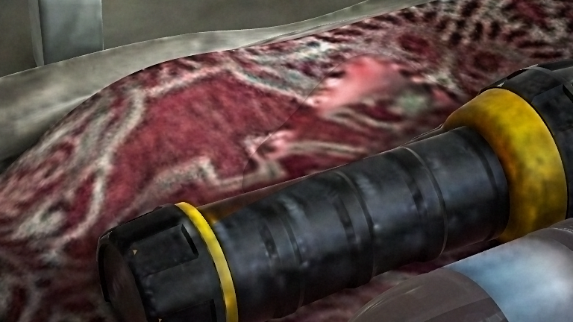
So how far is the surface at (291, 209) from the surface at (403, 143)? 85 mm
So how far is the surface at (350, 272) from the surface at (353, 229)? 16 mm
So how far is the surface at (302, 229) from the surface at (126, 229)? 57 mm
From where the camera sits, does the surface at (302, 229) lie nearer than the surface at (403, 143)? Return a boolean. true
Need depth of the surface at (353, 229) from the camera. 469 mm
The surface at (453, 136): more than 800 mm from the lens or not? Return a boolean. false
